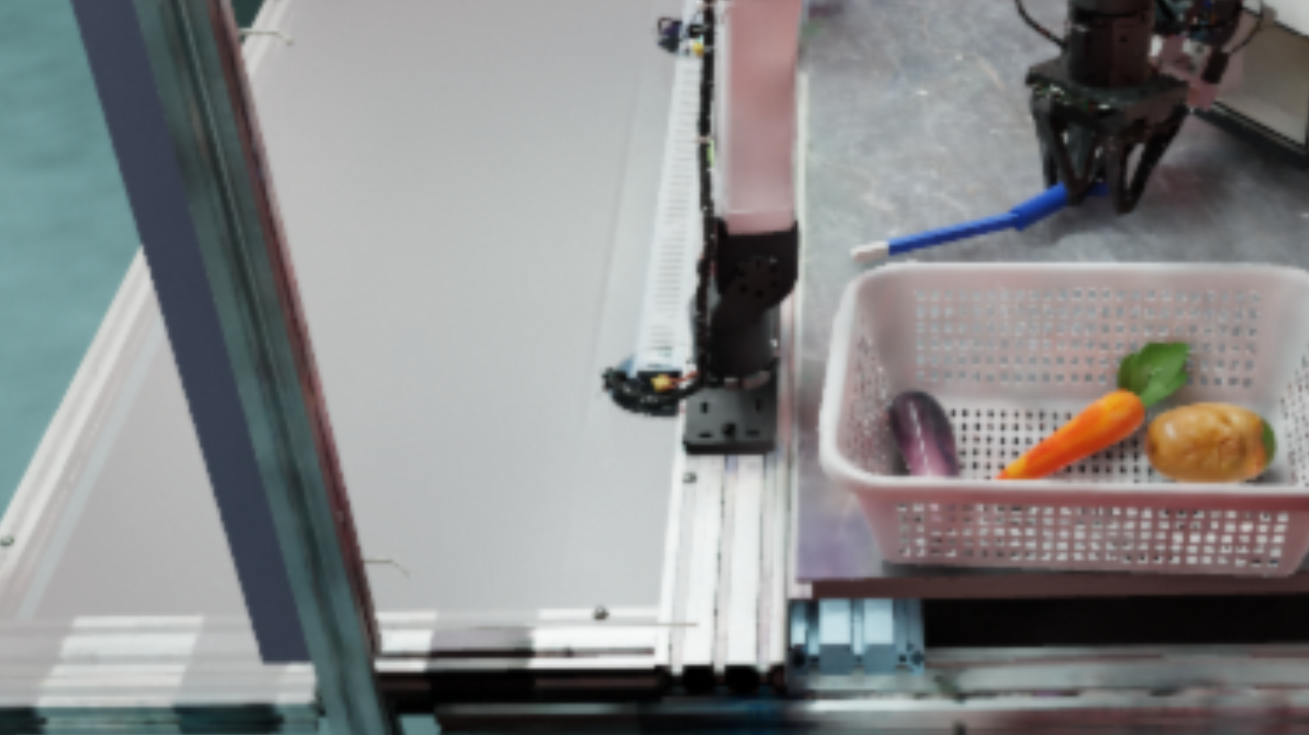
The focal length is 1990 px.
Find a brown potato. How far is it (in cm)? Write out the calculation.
Position in the image: (1219, 449)
Edge pixels: (1144, 442), (1276, 442)
Size in the image = 1276 − 1144 = 132 px
True size ≈ 8.9 cm
Depth = focal length × true size / size in the image = 1990 × 8.9 / 132 = 134.2 cm
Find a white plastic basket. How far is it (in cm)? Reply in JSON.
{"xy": [1293, 309], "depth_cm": 143.1}
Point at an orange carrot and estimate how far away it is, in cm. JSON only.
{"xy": [1128, 407], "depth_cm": 144.4}
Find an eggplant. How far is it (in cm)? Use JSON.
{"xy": [925, 418], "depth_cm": 144.2}
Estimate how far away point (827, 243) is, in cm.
172.3
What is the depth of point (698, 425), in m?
1.509
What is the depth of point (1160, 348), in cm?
146.5
